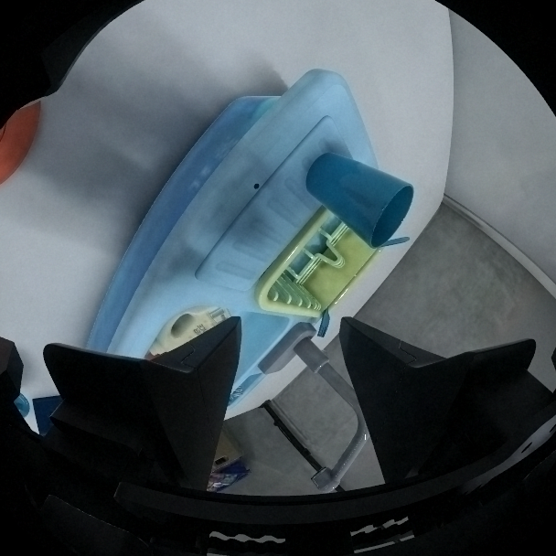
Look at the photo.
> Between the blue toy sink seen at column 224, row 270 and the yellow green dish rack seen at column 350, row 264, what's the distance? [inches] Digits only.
7.8
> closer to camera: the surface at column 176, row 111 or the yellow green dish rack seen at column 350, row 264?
surface at column 176, row 111
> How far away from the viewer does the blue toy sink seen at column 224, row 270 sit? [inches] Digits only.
5.8
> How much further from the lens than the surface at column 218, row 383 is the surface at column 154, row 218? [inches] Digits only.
3.8
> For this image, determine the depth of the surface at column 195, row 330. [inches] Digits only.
9.0
